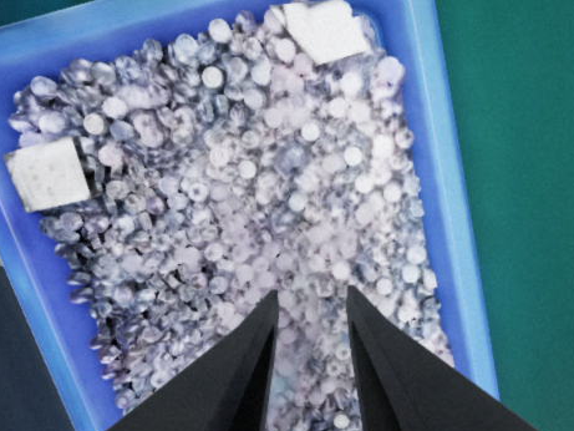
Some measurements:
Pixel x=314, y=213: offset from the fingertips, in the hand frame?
Right: 2 millimeters; up: 16 millimeters; forward: 60 millimeters.
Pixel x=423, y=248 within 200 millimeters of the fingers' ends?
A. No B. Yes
B.
